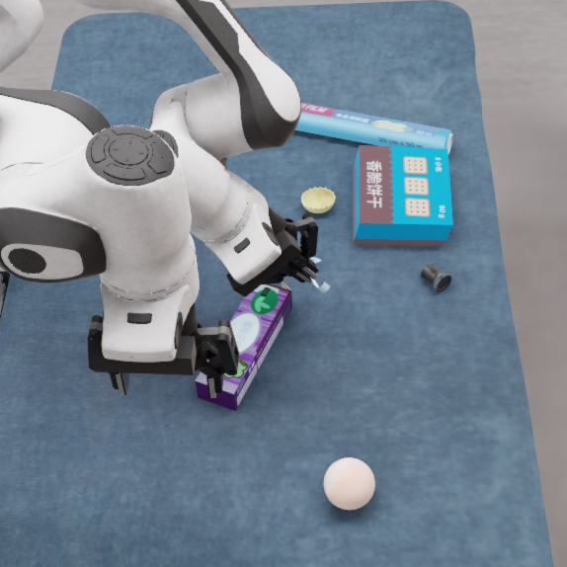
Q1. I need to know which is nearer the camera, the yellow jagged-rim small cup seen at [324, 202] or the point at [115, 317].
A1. Going with the point at [115, 317].

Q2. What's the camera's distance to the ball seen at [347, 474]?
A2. Depth: 1.39 meters.

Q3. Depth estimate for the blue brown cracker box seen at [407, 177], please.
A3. I'd estimate 1.72 meters.

